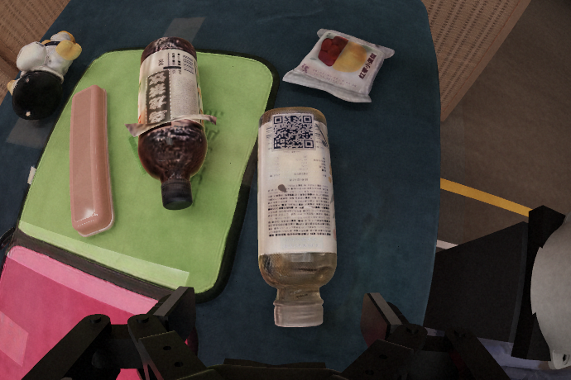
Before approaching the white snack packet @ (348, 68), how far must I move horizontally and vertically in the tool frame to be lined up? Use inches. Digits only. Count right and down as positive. +2.9, -7.3
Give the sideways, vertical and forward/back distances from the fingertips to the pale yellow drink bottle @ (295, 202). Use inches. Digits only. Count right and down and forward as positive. +0.4, -1.8, +3.1
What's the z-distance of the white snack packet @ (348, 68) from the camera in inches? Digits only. 11.5
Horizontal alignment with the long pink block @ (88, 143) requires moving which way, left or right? left
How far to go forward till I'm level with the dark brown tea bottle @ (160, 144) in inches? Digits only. 3.7
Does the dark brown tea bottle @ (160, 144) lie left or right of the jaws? left
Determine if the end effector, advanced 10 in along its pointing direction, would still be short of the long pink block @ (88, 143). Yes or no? no
